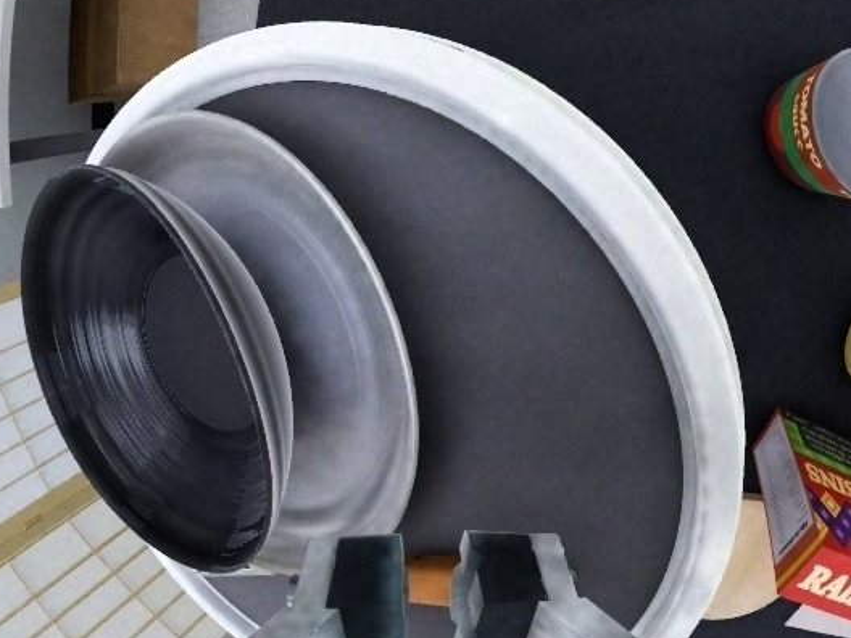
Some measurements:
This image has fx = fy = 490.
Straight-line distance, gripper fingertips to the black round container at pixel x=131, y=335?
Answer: 16.2 centimeters
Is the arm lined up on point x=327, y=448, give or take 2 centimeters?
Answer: nope
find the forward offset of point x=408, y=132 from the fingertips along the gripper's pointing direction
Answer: 6.0 centimeters
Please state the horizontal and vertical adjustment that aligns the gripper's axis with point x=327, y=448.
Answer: left: 3.2 centimeters, then down: 2.3 centimeters
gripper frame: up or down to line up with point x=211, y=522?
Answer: down
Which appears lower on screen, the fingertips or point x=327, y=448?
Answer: the fingertips
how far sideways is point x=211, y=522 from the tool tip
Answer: left: 7.9 centimeters
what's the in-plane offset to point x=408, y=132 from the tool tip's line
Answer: left: 0.5 centimeters, then up: 7.5 centimeters
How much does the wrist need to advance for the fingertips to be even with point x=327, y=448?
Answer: 6.9 centimeters
